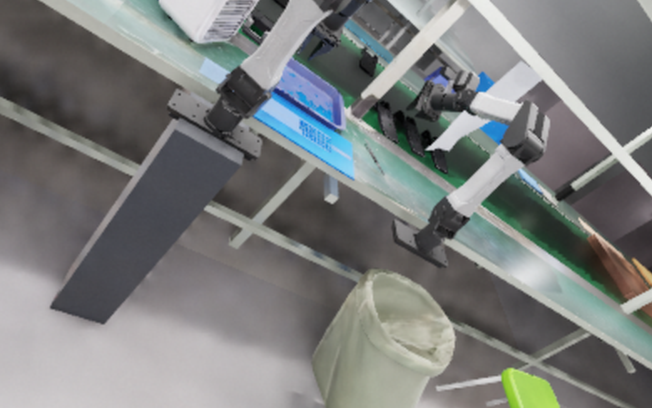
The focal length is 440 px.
Q: Quick one: the green bag at (388, 313) or the white appliance at (203, 5), which is farther out from the camera? Answer in a sentence.
A: When the white appliance at (203, 5) and the green bag at (388, 313) are compared by camera distance, the farther is the green bag.
Q: From this vantage point, how far off is the blue mat at (318, 142)? Answer in metres. Answer in a sentence.
A: Judging by eye, the blue mat at (318, 142) is 1.1 m from the camera.
Q: How far is the green bag at (388, 313) to the surface at (258, 301)? Answer in metres. Answer in a sentence.
A: The distance from the green bag at (388, 313) to the surface at (258, 301) is 0.5 m.
Q: Which is nearer in depth, the blue tray at (310, 81) or the surface at (258, 301)? Answer in a sentence.
A: Comparing the blue tray at (310, 81) with the surface at (258, 301), the nearer to the camera is the blue tray at (310, 81).
